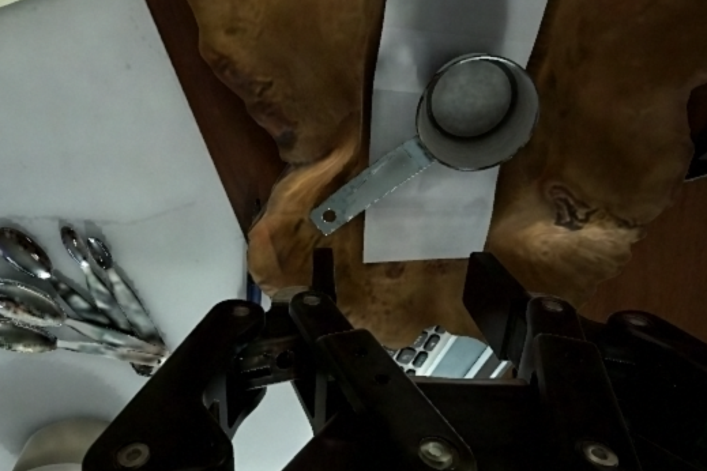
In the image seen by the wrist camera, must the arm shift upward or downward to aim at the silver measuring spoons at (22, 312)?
down
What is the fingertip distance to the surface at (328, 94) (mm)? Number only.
94
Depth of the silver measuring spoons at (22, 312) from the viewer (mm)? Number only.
293
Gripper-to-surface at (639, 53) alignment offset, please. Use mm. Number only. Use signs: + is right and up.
124, 75
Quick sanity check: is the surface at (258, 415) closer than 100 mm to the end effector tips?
no
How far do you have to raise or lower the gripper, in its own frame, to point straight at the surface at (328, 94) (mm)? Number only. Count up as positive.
57
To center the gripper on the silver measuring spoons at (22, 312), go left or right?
left
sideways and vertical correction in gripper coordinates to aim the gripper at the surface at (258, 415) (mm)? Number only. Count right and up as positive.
-75, -201
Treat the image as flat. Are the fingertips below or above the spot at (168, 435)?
above
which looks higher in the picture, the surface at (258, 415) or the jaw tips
the jaw tips
